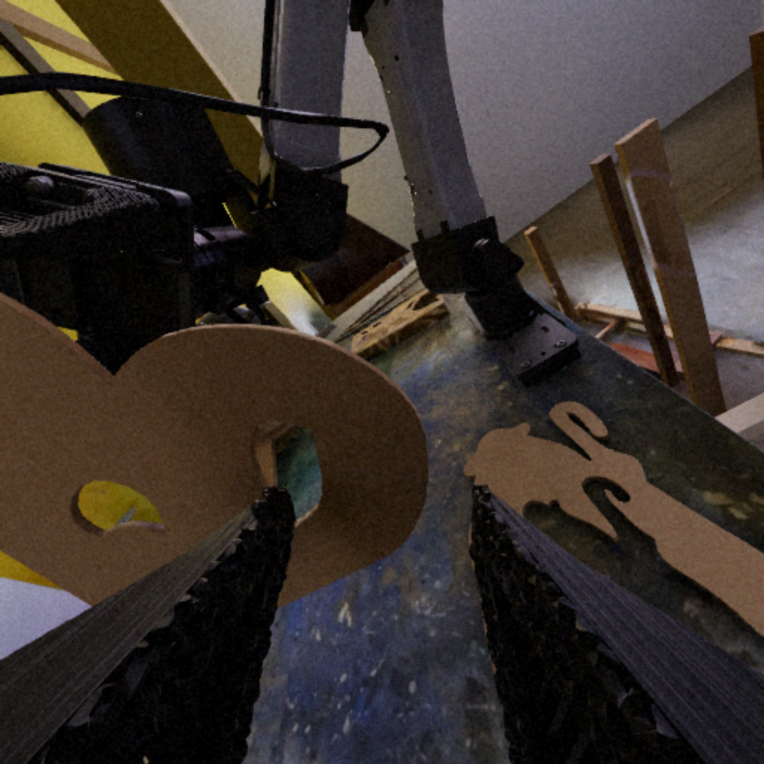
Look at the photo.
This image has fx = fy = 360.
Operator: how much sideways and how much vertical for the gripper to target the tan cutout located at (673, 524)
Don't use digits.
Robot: Right: one hundred eighty-one millimetres / down: one hundred three millimetres.
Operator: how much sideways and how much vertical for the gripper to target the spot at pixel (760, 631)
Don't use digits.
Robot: Right: one hundred eighty-four millimetres / down: one hundred eleven millimetres.
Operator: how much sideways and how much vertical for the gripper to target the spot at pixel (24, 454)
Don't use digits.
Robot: Left: one hundred sixteen millimetres / up: one millimetre.
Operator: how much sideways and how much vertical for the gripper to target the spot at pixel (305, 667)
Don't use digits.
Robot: Left: sixty-nine millimetres / down: two hundred ninety millimetres.
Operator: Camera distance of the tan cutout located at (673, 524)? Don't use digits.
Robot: Two hundred twenty-three millimetres.
